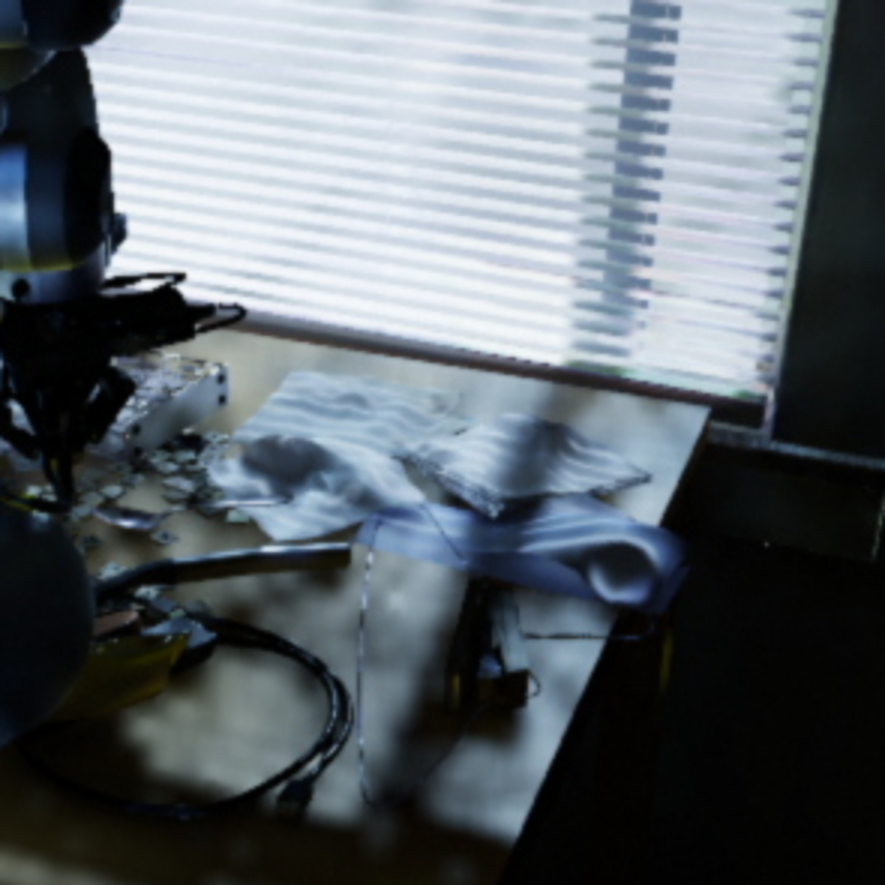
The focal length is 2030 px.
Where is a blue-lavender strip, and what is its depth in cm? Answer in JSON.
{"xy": [598, 541], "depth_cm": 166.2}
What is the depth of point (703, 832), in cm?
225.2
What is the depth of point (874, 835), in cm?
217.1
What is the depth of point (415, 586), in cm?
166.8
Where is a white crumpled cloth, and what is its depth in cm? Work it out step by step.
Location: (307, 466)
Edges: (219, 487), (414, 487)
Apparent size = 414 - 219 = 195 px
Physical size ~ 17.3 cm
Depth = focal length * physical size / apparent size = 2030 * 17.3 / 195 = 180.1 cm
